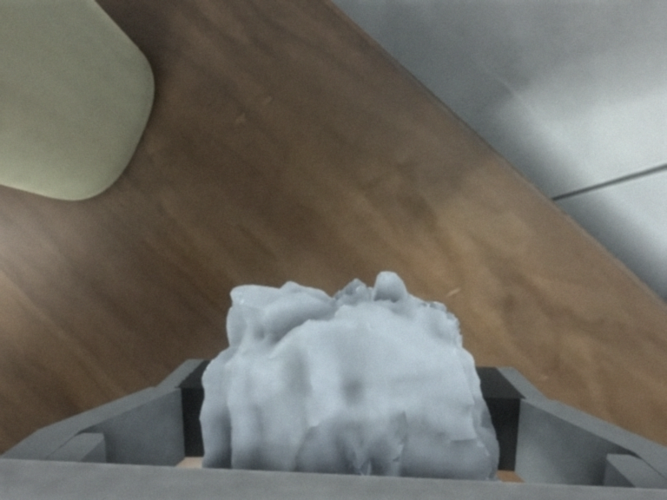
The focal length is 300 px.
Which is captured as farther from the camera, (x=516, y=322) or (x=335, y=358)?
(x=516, y=322)

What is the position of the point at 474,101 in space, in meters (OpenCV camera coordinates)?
(0.149, -0.157, 0.321)

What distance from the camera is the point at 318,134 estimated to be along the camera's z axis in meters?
0.228

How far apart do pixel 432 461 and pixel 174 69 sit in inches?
11.33

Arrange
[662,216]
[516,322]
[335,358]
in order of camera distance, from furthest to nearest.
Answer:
1. [662,216]
2. [516,322]
3. [335,358]

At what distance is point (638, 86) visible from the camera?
193 millimetres

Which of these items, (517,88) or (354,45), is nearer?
(354,45)

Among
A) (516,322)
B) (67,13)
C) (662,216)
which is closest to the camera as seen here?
(67,13)

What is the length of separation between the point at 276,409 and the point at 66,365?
27.0 cm

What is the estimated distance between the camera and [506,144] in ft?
1.073

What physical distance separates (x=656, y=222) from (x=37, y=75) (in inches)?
17.12

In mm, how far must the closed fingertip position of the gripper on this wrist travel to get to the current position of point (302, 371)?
46

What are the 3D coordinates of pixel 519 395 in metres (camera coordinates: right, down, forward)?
(0.042, 0.033, 0.069)

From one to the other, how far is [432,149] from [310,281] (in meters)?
0.133

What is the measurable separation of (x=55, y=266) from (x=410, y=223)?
0.890 ft

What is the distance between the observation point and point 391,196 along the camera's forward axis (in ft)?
0.737

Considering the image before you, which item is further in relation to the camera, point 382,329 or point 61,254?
point 61,254

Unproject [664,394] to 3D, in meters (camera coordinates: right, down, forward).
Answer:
(0.233, 0.102, 0.214)

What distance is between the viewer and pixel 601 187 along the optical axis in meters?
0.267

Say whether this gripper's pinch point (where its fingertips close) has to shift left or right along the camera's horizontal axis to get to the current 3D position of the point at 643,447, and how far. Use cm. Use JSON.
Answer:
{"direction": "right", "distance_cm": 4.9}

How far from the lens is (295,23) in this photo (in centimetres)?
23.0

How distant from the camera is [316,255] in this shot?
22.6 centimetres

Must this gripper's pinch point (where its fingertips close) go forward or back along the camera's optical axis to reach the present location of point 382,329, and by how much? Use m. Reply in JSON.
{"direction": "back", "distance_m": 0.035}

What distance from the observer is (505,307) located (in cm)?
22.0

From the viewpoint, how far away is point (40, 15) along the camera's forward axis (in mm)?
148

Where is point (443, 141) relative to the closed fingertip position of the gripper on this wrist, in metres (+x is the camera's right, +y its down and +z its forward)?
(0.077, -0.120, 0.135)

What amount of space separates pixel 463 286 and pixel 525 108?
0.183 m
